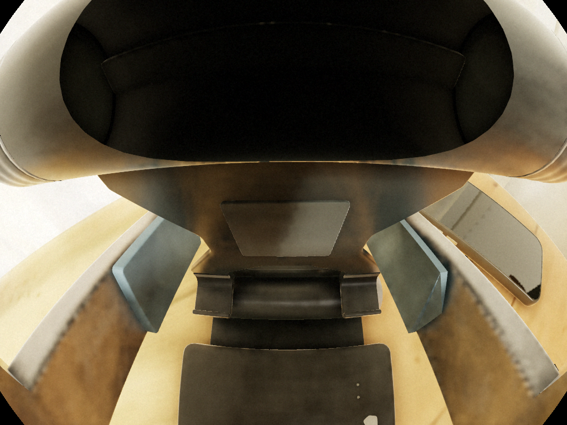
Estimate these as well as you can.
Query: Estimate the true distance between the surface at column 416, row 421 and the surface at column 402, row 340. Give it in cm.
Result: I get 5.1 cm.
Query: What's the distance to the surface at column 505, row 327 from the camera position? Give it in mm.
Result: 20 mm from the camera.
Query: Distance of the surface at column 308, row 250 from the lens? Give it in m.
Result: The camera is 0.066 m from the surface at column 308, row 250.
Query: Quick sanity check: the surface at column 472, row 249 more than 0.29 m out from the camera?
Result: No.
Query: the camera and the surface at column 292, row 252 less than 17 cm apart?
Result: Yes.
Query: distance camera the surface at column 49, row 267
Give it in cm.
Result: Close to 12.8 cm.
